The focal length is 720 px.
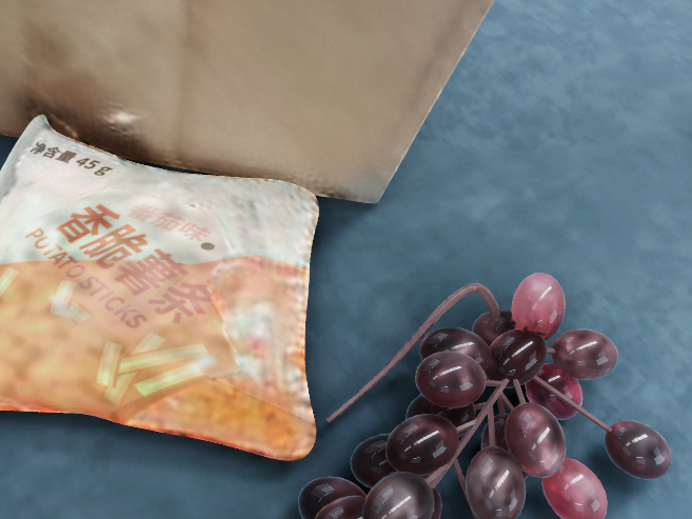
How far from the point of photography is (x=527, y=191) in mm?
303

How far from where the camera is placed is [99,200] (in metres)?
0.229

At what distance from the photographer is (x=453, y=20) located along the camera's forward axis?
20.6cm

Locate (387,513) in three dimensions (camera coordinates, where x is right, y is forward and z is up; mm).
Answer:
(11, 187, -67)

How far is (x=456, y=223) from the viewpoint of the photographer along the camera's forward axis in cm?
28.8

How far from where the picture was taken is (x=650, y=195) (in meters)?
0.317

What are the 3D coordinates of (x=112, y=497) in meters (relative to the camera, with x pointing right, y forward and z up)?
(-0.070, 0.213, -0.071)

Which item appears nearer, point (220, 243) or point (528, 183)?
point (220, 243)

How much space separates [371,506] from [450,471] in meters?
0.056

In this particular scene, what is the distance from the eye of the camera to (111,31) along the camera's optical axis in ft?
0.720

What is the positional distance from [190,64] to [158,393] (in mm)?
103

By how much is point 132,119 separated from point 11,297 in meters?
0.076

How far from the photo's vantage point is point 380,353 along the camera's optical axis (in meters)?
0.254

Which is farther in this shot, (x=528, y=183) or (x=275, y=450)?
(x=528, y=183)

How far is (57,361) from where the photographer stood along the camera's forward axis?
20.7 cm

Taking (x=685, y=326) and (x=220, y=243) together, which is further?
(x=685, y=326)

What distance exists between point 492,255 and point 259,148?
0.328 feet
